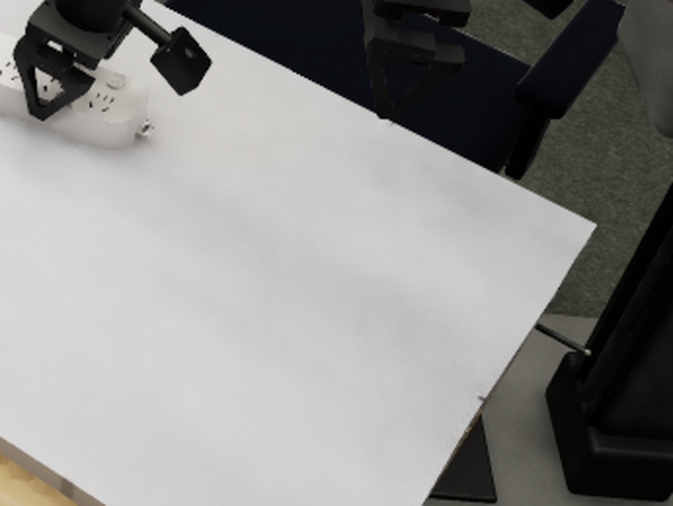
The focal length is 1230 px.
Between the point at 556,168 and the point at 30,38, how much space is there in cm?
147.1

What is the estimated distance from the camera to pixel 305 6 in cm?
165.7

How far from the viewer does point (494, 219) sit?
1083 millimetres

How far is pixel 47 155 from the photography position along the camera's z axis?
3.343 ft

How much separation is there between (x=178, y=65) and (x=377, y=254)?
0.23 m

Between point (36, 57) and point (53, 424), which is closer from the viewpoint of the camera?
point (53, 424)

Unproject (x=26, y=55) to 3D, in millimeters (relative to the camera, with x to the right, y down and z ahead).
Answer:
(-247, -157, 965)

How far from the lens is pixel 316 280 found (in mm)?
985

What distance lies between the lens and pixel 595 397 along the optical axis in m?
1.44

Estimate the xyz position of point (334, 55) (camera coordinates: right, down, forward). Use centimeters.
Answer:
(-0.3, -25.5, 159.1)

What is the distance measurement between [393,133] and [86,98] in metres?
0.29

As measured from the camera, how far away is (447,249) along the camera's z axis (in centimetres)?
104.4

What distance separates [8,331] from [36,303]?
0.03 meters

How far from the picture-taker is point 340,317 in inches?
37.86

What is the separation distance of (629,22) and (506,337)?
1.205 feet

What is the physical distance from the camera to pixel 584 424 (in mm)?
1474

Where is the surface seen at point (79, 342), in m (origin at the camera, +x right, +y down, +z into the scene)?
(-0.186, 0.065, 0.885)

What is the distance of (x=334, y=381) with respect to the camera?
91.4 cm

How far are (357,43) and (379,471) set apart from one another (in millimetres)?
867

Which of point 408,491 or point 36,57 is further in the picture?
point 36,57
